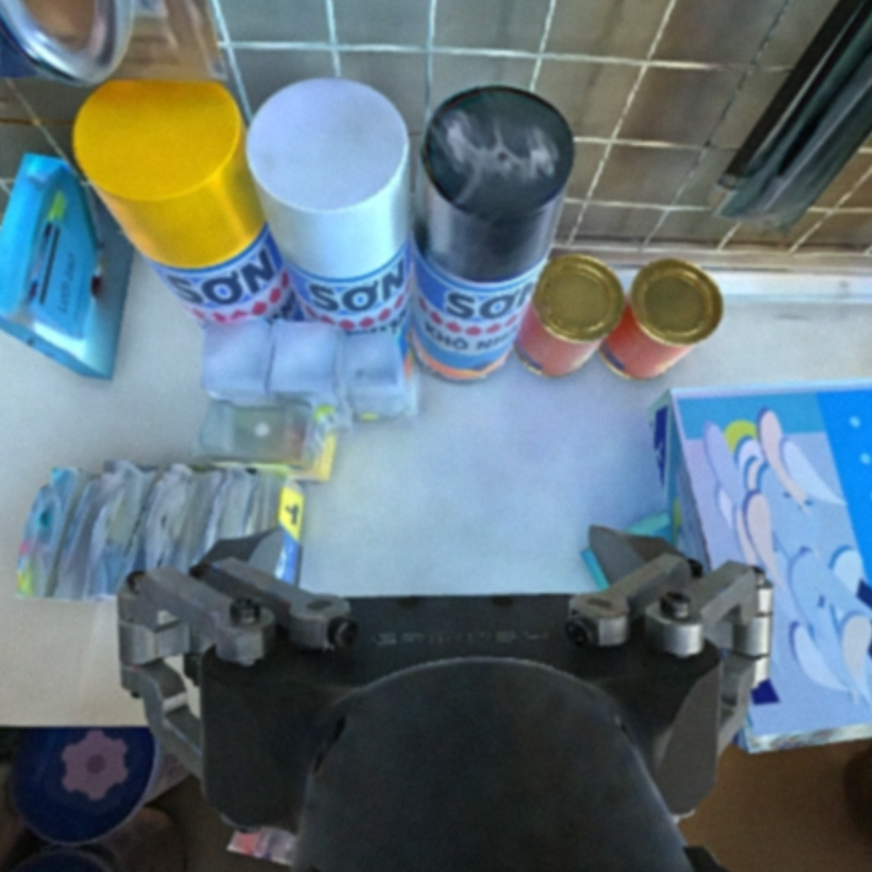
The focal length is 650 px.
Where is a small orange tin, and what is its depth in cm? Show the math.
Position in the image: (665, 315)
Endpoints: (609, 369), (706, 272)
Size in pixels = √((706 − 609)² + (369 − 272)²) = 137 px
Physical size ≈ 8.7 cm
Distance = focal length × physical size / size in pixels = 650 × 8.7 / 137 = 41.3 cm
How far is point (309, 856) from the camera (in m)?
0.070
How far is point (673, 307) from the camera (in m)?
0.384
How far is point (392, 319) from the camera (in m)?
0.363
